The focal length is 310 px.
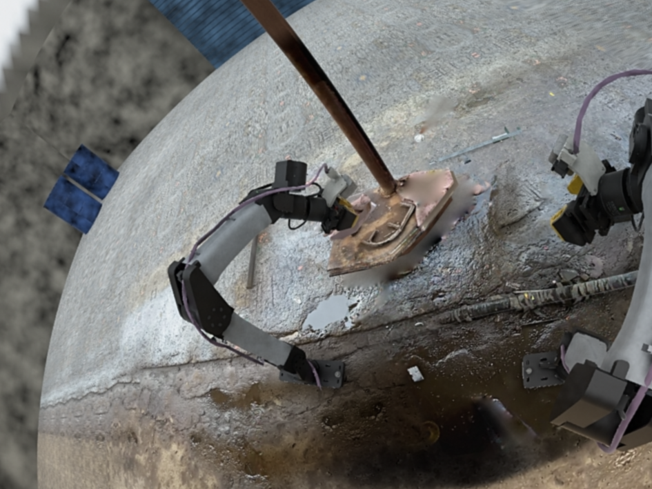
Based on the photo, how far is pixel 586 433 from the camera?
0.164 metres

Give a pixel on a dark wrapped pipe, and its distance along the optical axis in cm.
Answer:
(563,294), 51.0 cm

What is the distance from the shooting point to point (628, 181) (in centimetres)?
21.7

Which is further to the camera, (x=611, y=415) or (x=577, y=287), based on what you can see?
(x=577, y=287)

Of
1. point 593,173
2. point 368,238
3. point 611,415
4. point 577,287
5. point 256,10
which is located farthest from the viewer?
point 368,238

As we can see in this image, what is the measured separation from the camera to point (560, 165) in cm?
29.1

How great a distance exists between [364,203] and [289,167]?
213 millimetres

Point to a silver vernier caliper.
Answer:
(508, 135)

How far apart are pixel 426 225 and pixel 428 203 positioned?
0.190 ft

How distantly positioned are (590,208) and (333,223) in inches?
20.14

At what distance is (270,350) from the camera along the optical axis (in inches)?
24.22

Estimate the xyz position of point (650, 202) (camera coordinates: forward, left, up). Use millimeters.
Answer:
(151, -272, 35)

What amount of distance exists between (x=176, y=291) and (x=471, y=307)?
0.607 m

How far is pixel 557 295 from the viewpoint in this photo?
0.517 metres

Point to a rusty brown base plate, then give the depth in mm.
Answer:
(414, 220), 719 mm

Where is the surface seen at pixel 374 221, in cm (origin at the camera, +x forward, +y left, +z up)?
(79.3, -12.6, 6.0)

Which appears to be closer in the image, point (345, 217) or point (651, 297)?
point (651, 297)

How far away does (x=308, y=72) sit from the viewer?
53.7cm

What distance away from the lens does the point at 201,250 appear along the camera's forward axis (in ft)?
1.632

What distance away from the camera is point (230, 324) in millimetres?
524
